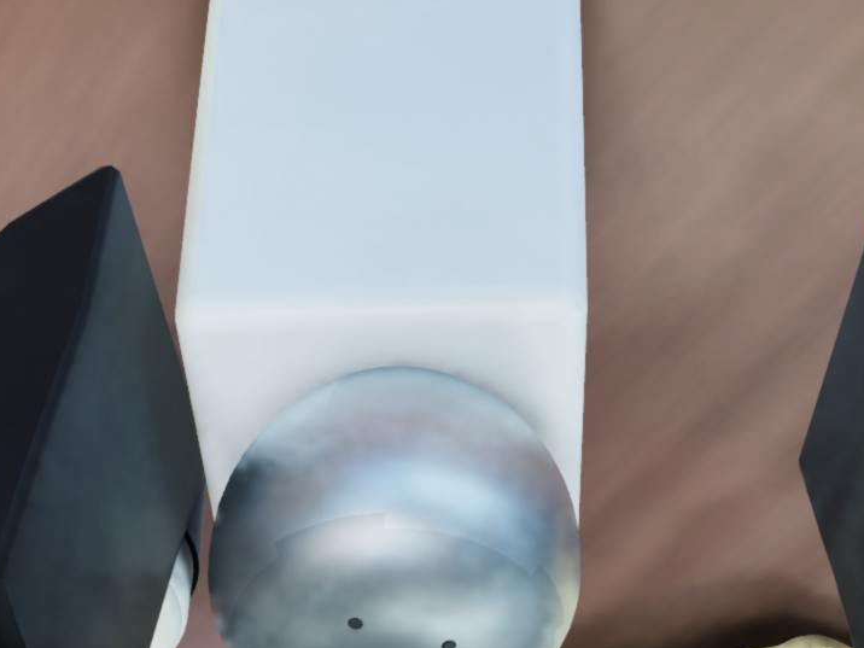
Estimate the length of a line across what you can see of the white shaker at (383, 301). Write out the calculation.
Actual size ≈ 2.9 cm
Edges: (176, 301), (587, 301)
Size in the image = 587 - 176 = 411 px
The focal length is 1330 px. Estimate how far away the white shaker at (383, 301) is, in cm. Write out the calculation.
Distance from the camera = focal length × actual size / size in the image = 1330 × 2.9 / 411 = 9.4 cm
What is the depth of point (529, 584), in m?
0.084
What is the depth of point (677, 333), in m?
0.168
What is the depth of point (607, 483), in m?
0.184
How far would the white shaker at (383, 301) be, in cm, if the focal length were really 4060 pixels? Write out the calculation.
Distance from the camera = focal length × actual size / size in the image = 4060 × 2.9 / 411 = 28.6 cm
